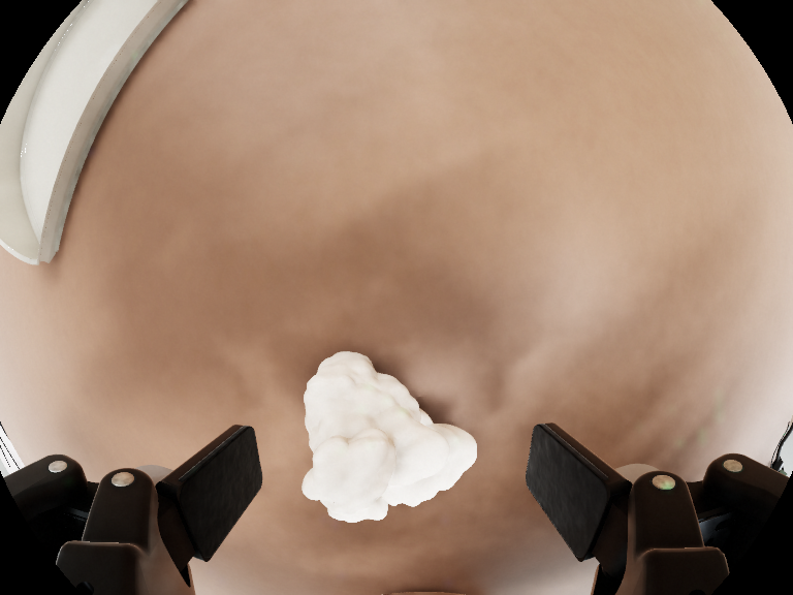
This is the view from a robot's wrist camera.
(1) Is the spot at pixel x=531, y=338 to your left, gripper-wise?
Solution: No.
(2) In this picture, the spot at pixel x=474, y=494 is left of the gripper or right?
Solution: I'd say right.
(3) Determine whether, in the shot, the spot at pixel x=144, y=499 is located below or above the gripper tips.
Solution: The spot at pixel x=144, y=499 appears below the gripper tips in the shot.
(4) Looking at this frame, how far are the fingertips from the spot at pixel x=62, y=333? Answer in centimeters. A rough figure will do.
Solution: The gap is 20 centimeters.
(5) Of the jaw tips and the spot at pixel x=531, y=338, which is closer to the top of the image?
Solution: The spot at pixel x=531, y=338 is nearer the top of the image than the jaw tips.
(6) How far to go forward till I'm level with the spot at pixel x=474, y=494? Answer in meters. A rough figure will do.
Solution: Close to 0.02 meters.
